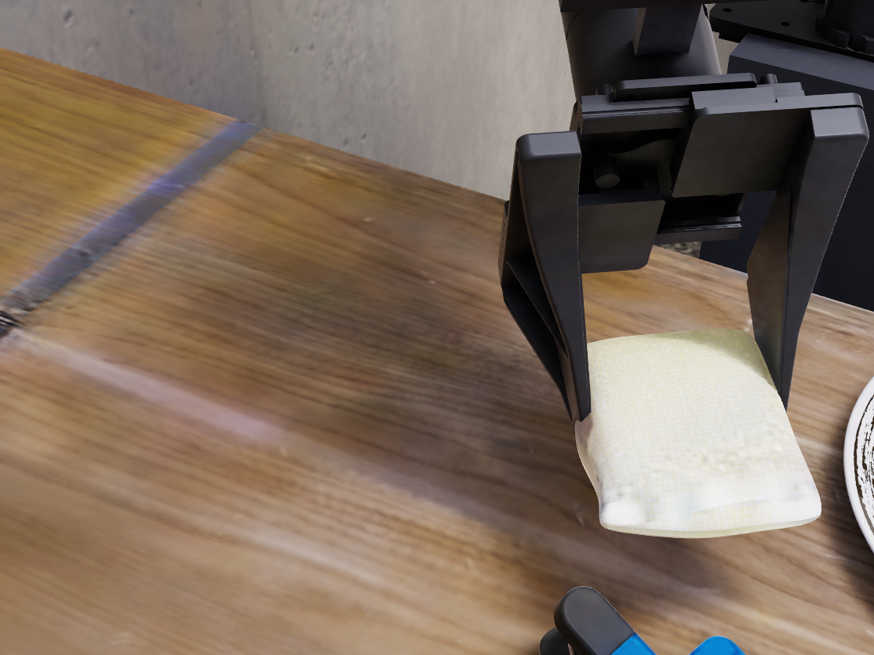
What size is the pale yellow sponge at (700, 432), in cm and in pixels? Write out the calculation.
Actual size ≈ 8.0 cm
Edge pixels: (577, 448), (789, 422)
Apparent size = √((789 − 577)² + (448 − 422)²) = 214 px
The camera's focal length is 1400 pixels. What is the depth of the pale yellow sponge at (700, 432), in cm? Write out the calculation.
Distance from the camera = focal length × actual size ÷ apparent size = 1400 × 8.0 ÷ 214 = 52.3 cm
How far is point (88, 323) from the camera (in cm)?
66.8
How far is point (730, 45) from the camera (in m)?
2.29
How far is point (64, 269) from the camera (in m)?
0.70
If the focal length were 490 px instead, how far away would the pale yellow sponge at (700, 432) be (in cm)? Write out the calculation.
Distance from the camera = focal length × actual size ÷ apparent size = 490 × 8.0 ÷ 214 = 18.3 cm
